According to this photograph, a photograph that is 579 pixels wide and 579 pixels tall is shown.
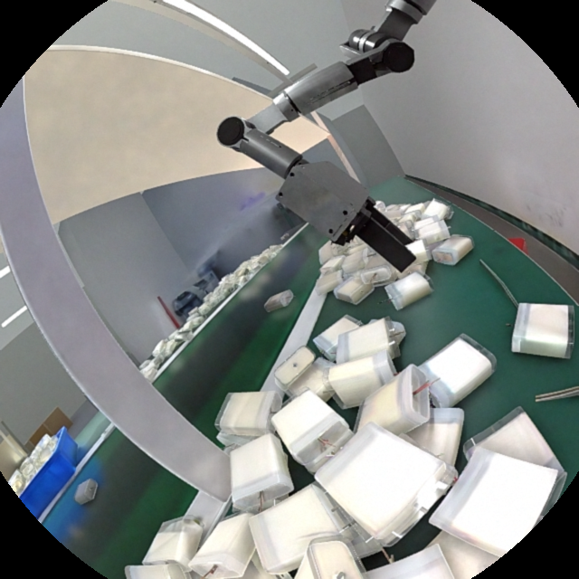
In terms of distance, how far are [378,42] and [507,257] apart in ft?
1.148

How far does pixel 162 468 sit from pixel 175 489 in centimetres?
5.4

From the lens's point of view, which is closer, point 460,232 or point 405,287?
point 405,287

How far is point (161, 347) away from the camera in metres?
0.637

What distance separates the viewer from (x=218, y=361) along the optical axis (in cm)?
40.7

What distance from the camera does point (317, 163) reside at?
0.281 m

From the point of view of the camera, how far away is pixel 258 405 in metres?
0.180

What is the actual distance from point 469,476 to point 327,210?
242mm

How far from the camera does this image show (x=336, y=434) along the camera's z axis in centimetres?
13.7

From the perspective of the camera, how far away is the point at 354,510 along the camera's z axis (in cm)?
6.2

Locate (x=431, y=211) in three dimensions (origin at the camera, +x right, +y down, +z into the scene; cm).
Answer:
(26.9, -14.8, 37.4)

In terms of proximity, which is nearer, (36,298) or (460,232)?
(36,298)

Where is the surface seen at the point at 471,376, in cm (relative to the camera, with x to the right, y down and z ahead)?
(11.7, 5.6, 11.2)

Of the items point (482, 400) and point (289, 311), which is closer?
point (482, 400)

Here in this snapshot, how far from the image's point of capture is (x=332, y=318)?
32.1 cm

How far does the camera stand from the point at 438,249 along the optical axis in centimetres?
27.0

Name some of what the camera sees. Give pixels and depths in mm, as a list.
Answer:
- white rounded box [421, 255]: 261 mm
- white charger shell [554, 321]: 87 mm
